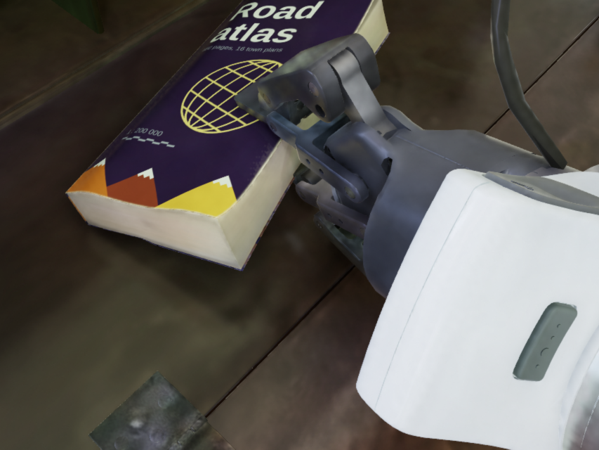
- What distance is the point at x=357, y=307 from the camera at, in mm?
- Roughly 324 millimeters.
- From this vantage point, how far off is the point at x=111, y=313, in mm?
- Roughly 312 millimeters.
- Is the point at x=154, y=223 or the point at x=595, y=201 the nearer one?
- The point at x=595, y=201.
